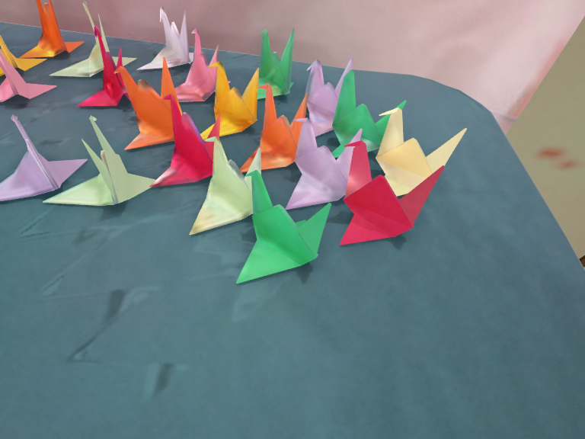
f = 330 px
Estimate the real-world distance between the pale green crane at pixel (237, 206) and the red crane at pixel (196, 167).
[1] 2.4cm
[2] 3.9cm
2
Which is the closer of the two, the pale green crane at pixel (237, 206) or the orange crane at pixel (152, 130)?
[1] the pale green crane
[2] the orange crane
1
Measure how far the yellow crane at pixel (235, 120) and the orange crane at pixel (152, 130) are from each other.
[1] 8.0cm
[2] 5.5cm
[3] 11.7cm
2
Which one is less deep in the scene, the yellow crane at pixel (235, 120) or the point at (343, 187)?
[1] the point at (343, 187)
[2] the yellow crane at pixel (235, 120)
1
Depth-wise, how much farther is the point at (225, 116) than the red crane at pixel (196, 167)?
[1] 3.4cm
[2] 13.7cm
[3] 6.8cm
[4] 1.7cm
1
checking depth order, the point at (228, 174) or the point at (380, 134) nearer the camera?
[1] the point at (380, 134)
[2] the point at (228, 174)
2
